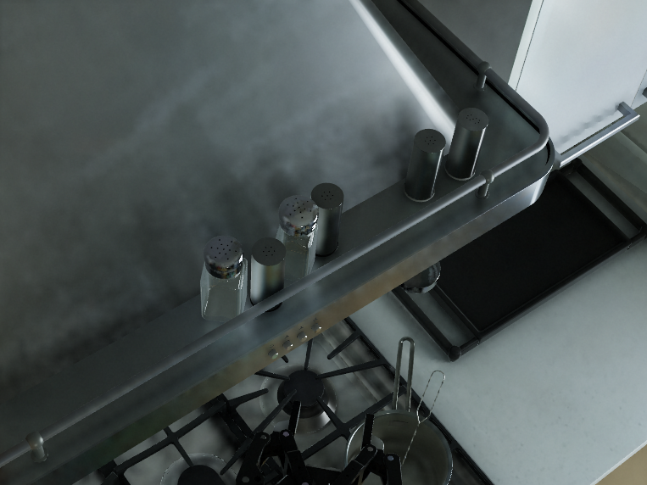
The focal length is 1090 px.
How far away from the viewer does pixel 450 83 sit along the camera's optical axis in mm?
1243

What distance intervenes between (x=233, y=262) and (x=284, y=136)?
15.4cm

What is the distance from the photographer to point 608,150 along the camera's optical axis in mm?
2186

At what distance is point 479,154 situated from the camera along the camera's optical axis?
1.184m

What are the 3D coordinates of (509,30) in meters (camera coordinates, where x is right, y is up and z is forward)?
(0.217, 0.248, 1.274)

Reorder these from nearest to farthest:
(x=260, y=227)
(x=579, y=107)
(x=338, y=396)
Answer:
(x=260, y=227) → (x=579, y=107) → (x=338, y=396)

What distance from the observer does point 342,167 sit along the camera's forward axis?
110.6 cm

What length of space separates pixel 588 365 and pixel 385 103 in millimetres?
1020

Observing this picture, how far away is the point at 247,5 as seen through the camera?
3.222ft

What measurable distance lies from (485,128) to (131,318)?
1.310ft

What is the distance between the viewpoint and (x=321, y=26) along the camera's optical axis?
1.035 metres

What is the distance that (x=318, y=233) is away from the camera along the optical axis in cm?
106.1

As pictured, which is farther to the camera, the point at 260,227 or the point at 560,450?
the point at 560,450

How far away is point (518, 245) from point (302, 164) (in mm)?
1082

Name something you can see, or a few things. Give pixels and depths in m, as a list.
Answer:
- steel shaker (420, 182): 1.115 m
- black griddle tray (468, 289): 2.015 m

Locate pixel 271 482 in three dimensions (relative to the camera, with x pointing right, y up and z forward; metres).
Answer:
(-0.084, -0.388, 1.763)

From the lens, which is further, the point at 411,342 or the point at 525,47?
the point at 411,342

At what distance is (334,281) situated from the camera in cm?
107.6
